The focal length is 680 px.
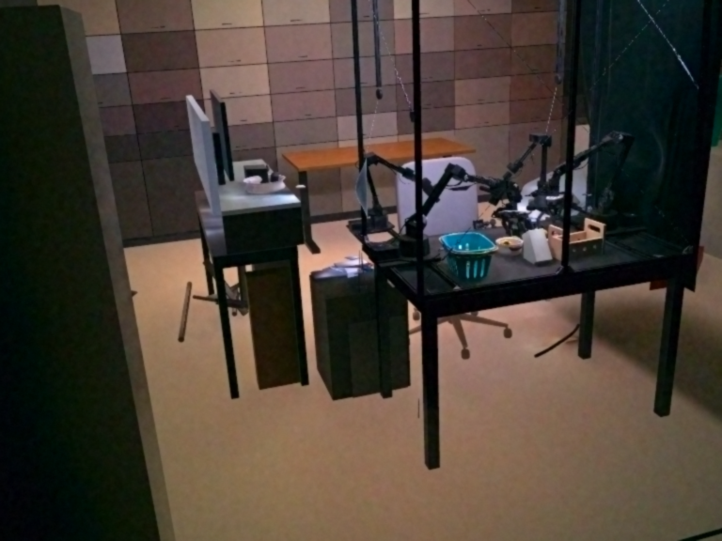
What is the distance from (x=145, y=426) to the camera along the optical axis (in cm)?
173.9

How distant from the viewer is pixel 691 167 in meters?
2.778

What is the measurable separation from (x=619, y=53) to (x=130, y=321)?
8.212 ft

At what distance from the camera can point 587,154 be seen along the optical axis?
3.051 metres

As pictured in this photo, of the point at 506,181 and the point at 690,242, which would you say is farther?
the point at 506,181

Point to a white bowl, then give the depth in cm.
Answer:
[273,186], 337.7 cm

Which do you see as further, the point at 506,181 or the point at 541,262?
the point at 506,181

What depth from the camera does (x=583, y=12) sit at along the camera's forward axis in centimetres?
336.5

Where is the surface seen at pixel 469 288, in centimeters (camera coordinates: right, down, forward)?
(41.1, 6.9, 257.5)

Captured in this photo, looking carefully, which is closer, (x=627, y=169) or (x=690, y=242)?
(x=690, y=242)

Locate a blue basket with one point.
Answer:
(477, 238)

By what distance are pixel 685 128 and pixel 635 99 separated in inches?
14.36

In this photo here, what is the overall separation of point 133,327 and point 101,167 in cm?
44.8

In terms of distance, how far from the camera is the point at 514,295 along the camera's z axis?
2.667 meters

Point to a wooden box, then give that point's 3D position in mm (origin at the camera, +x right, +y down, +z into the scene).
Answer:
(588, 241), at (958, -121, 2862)

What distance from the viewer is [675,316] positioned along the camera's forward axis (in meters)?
2.915

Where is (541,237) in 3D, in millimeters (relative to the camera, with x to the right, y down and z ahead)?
(755, -139, 2840)

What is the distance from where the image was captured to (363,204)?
113.22 inches

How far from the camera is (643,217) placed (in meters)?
3.178

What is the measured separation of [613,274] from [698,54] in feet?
3.005
